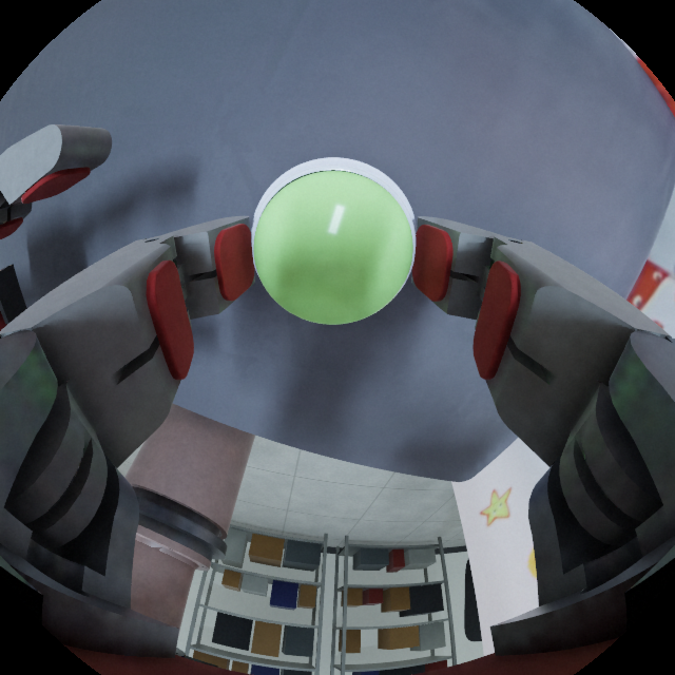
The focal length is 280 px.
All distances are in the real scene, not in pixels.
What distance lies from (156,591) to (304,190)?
0.367 meters

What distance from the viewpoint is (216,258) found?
9.9 cm

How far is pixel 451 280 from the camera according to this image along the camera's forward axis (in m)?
0.103

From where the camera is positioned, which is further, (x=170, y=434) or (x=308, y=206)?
(x=170, y=434)

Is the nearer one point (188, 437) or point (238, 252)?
point (238, 252)

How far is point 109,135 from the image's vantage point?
7.3 centimetres

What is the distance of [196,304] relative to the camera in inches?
4.06

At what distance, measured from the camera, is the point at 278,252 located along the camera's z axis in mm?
113

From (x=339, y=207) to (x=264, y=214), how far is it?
0.032 meters

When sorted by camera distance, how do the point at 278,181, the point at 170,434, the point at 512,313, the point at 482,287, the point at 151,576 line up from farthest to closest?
the point at 170,434
the point at 151,576
the point at 278,181
the point at 482,287
the point at 512,313

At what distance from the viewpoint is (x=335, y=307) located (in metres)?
0.127

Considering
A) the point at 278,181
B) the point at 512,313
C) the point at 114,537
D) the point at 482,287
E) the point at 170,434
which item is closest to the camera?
the point at 114,537

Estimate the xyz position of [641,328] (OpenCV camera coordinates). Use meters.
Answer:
(0.052, -0.002, 0.029)

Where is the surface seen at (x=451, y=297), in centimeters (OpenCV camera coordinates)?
(4.6, -1.6, 10.6)

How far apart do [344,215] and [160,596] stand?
1.209 feet

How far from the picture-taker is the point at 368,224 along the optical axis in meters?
0.106

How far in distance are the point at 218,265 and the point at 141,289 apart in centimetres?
5.2

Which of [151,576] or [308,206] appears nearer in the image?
[308,206]

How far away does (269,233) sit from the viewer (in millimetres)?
110

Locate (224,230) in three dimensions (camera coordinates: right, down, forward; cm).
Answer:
(-4.5, -4.2, 10.0)

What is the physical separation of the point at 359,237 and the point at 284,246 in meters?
0.031

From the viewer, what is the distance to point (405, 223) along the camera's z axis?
110 millimetres

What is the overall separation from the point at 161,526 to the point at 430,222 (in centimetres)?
35.4
